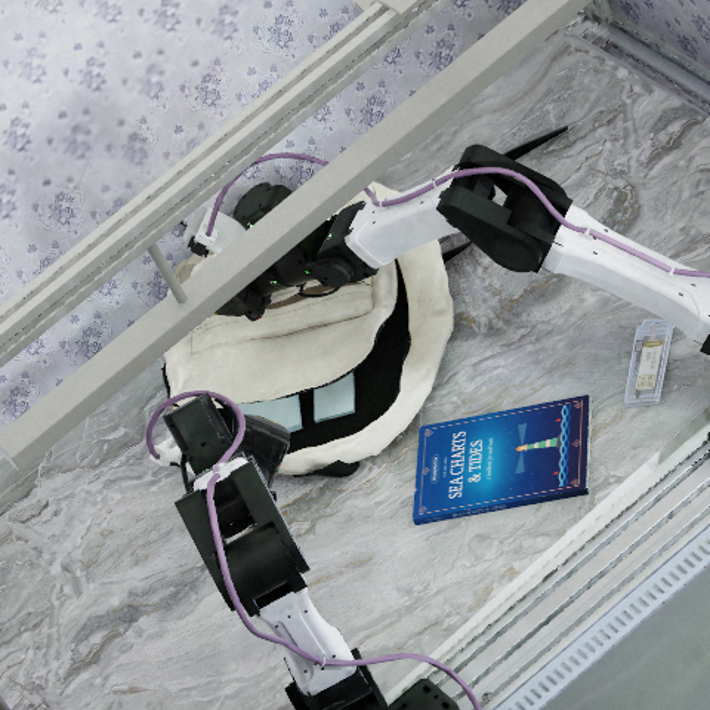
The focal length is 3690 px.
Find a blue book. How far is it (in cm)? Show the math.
Pixel: (512, 478)
Opposite edges: (415, 475), (591, 444)
Span in the image = √((591 - 415)² + (475 - 444)²) = 179 px
True span ≈ 20.7 cm
Depth = focal length · true span / span in the image = 3690 · 20.7 / 179 = 426.7 cm
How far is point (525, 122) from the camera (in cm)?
452.3
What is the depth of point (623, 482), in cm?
407.2
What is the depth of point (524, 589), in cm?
405.2
